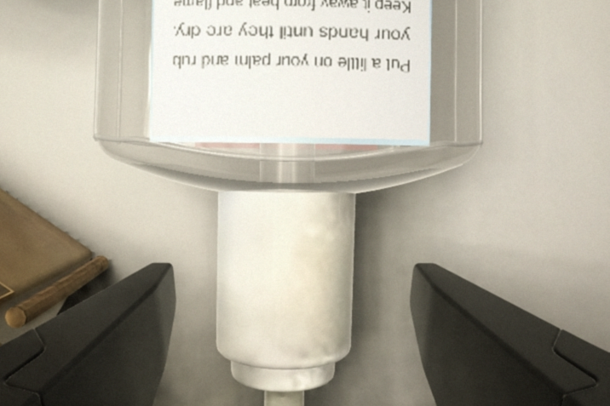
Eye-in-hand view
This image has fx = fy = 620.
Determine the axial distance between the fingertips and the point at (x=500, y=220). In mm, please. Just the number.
27
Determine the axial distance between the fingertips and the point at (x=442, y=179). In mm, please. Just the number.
32
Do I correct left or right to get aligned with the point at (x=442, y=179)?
right
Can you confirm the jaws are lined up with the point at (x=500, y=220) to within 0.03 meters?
no
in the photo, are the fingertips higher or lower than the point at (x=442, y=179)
lower
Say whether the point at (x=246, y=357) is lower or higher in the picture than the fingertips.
lower
